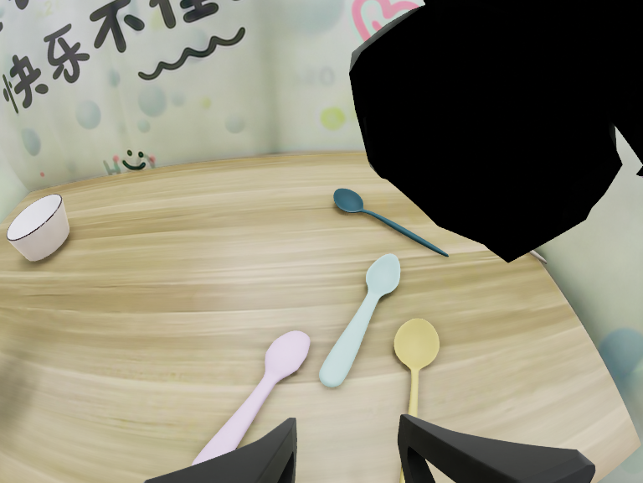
Depth difference? the white bowl at pixel (47,224) vs. the pink spoon at pixel (285,348).
approximately 6.7 centimetres
What's the distance from my viewpoint to the mint green spoon at pixel (378,277)?
approximately 31.8 centimetres
How far from the camera would you say the yellow spoon at pixel (422,341) is?
approximately 25.3 centimetres
How far would I have to move to get from the pink spoon at pixel (285,348) to pixel (125,249) in a straight line?
approximately 27.1 centimetres
